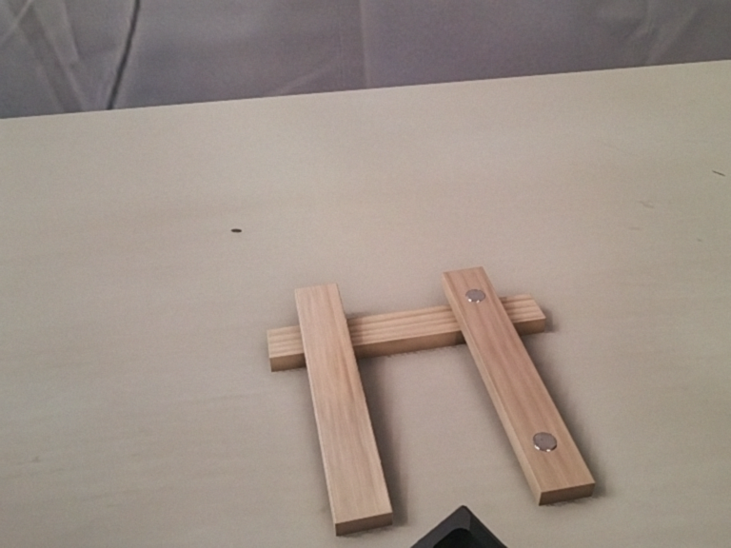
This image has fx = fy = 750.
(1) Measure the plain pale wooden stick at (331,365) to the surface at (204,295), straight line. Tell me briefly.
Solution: Somewhere around 90 mm.
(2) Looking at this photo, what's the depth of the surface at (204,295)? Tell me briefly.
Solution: Roughly 331 mm from the viewpoint.
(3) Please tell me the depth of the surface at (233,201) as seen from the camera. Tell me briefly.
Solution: Maybe 406 mm.
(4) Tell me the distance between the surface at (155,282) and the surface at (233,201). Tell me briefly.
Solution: Approximately 81 mm.
